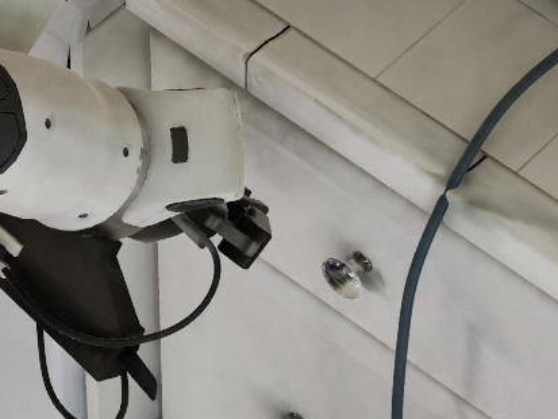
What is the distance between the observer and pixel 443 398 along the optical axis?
6.455ft

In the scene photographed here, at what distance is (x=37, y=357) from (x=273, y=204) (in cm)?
30.3

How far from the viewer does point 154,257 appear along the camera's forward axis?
2149 millimetres

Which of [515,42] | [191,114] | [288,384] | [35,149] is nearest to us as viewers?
[35,149]

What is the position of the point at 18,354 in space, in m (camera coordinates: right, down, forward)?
(-0.190, 0.106, 2.208)

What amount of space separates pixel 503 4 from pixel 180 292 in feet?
1.218

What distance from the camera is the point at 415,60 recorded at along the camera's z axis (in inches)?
73.12

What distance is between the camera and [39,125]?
1.606 meters

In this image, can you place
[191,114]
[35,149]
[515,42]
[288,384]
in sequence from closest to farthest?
[35,149] < [191,114] < [515,42] < [288,384]

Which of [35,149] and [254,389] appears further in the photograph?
[254,389]

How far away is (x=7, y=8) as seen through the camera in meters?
1.666

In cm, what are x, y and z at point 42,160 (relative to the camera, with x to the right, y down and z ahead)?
(-12.6, -2.6, 161.4)

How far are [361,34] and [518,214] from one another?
0.169 meters

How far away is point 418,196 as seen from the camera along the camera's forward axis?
181.2 centimetres

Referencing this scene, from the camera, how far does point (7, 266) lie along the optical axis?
1.779 metres

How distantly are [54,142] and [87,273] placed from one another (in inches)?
6.13

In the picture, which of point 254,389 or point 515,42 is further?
point 254,389

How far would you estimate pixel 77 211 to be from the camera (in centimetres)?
168.8

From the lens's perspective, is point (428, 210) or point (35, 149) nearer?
point (35, 149)

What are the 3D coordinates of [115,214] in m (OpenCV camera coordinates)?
(-0.092, 0.003, 1.707)

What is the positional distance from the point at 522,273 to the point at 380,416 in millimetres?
285

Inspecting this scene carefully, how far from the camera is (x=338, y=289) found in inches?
75.64

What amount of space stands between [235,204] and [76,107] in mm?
254
